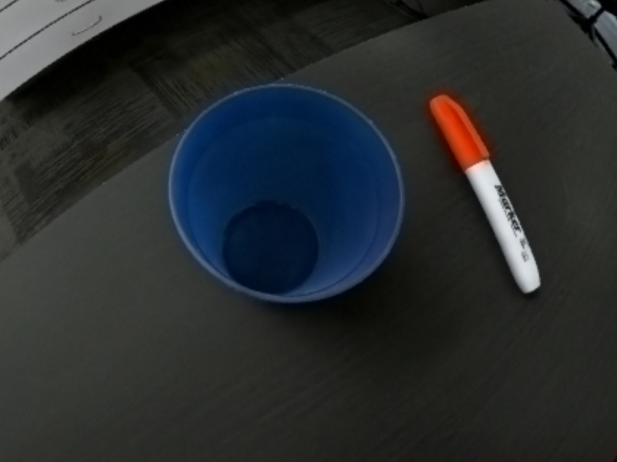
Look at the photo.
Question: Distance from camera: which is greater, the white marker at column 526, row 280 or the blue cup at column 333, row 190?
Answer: Farther: the white marker

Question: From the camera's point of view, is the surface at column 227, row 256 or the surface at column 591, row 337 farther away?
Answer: The surface at column 591, row 337, I'd say.

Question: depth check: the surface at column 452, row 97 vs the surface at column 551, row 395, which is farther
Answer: The farther one is the surface at column 452, row 97.

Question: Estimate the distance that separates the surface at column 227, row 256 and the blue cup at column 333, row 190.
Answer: Around 6 cm, point to point.

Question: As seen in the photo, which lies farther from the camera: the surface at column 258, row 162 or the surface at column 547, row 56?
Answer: The surface at column 547, row 56 lies farther out.

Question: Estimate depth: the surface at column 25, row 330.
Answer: Roughly 15 cm from the viewpoint.

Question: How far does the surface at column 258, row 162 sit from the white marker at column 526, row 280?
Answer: approx 17 cm

